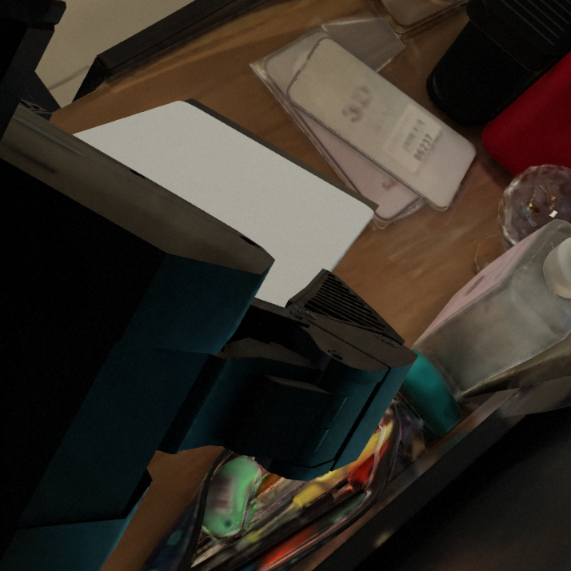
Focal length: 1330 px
How much distance separates the camera from the pump bottle seen at column 491, row 315? Report lengths in cm. Reply in plain English.
It's 78.6 cm away.
Estimate how far from the lens the navy pencil case seen at column 181, row 541 is. Report lengths in cm. Reply in plain English.
Close to 74.5 cm.
Depth reading at the screen protector packet seen at column 357, row 90? Report lengths in cm. Reply in plain English.
Looks like 93.2 cm.
So how far is the screen protector packet seen at column 357, row 90 from the pump bottle seen at column 491, row 315? Report lengths in cm. Reply in plain English.
22.3 cm
So how far away from us is the spot at column 283, row 325 in this picture? Report lengths in cm. Reply in plain English.
25.1 cm or so.
depth check: the spot at column 277, row 252 beyond the spot at column 385, row 447? Yes or no?
No
Where along the depth axis is the spot at column 55, row 381, counting from the camera? Report lengths in cm. Reply in plain English.
Estimated at 16.8 cm.
